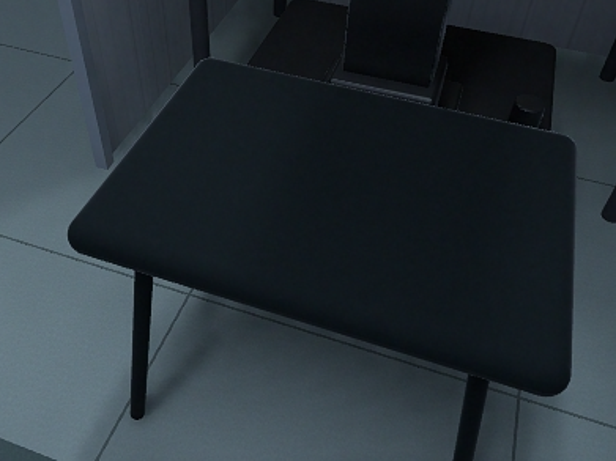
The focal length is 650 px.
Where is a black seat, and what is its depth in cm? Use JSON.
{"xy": [240, 151], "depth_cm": 83.1}
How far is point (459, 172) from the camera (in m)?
0.81
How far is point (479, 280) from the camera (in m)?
0.69
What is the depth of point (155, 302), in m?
1.21
